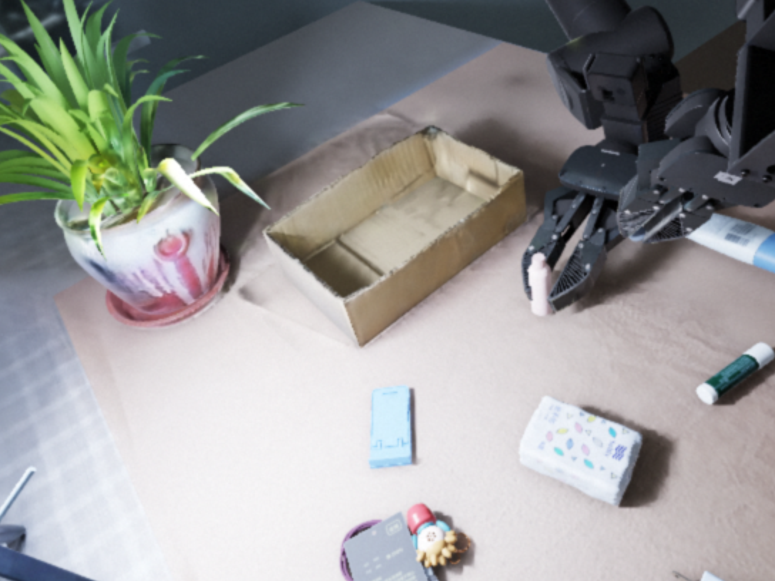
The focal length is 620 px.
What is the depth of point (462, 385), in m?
0.575
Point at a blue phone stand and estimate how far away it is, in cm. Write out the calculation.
Location: (391, 450)
Endpoints: (370, 426), (410, 426)
Size in the image = 410 - 370 = 40 px
Actual size ~ 3.6 cm
Depth = focal length * actual size / size in the image = 620 * 3.6 / 40 = 55.8 cm
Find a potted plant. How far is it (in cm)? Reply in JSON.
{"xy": [126, 211], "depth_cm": 66.4}
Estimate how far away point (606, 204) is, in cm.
61.7
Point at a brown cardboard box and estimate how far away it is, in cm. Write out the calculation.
Location: (355, 232)
Endpoints: (303, 295), (487, 153)
Size in the image = sqrt((487 - 303)**2 + (295 - 153)**2) = 232 px
Actual size ~ 27.0 cm
Depth = focal length * actual size / size in the image = 620 * 27.0 / 232 = 72.2 cm
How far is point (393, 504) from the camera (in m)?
0.503
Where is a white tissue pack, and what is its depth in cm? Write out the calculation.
Location: (556, 423)
Endpoints: (565, 483), (594, 415)
Size in the image = sqrt((594 - 565)**2 + (483 - 415)**2) = 74 px
Actual size ~ 5.8 cm
Depth = focal length * actual size / size in the image = 620 * 5.8 / 74 = 48.6 cm
